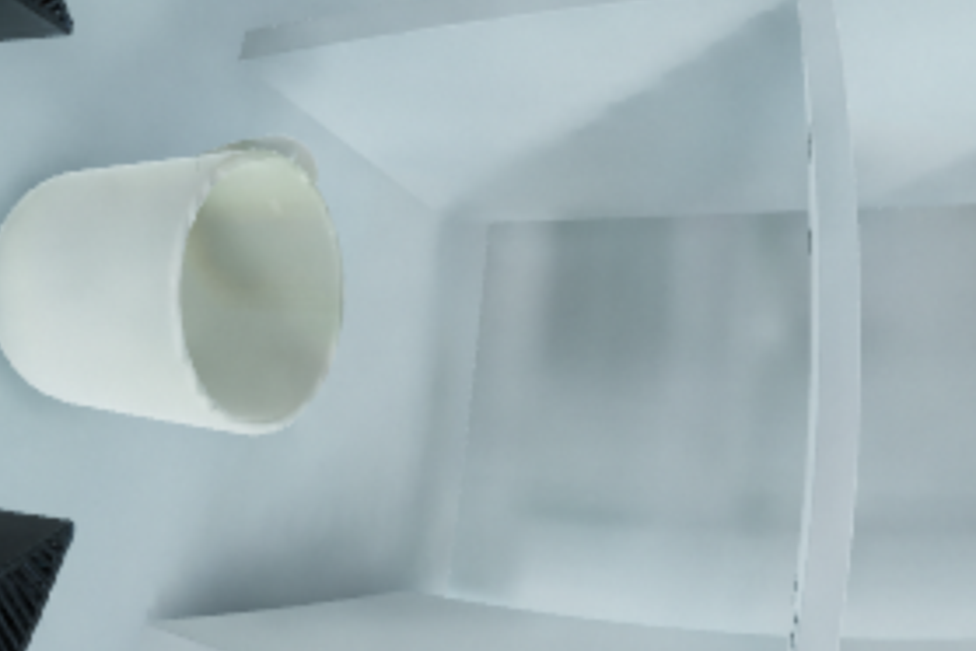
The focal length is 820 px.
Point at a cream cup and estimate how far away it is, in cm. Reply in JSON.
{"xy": [253, 313], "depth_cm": 28.4}
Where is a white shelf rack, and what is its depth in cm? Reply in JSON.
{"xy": [722, 99], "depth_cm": 34.5}
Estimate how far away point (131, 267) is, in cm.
20.9
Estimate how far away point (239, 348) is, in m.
0.28
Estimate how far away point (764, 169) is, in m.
0.41
